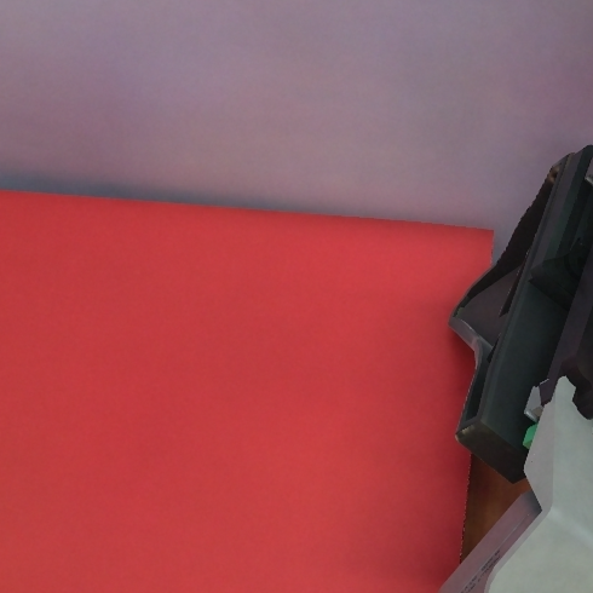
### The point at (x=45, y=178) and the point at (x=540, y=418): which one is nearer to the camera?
the point at (x=540, y=418)

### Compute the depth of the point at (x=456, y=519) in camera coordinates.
approximately 0.568 metres

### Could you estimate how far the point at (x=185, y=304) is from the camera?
approximately 0.625 metres

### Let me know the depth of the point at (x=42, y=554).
approximately 0.567 metres

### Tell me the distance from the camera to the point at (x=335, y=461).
approximately 0.583 metres

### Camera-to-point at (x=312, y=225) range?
approximately 0.645 metres

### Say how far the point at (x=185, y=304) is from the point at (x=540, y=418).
approximately 0.170 metres

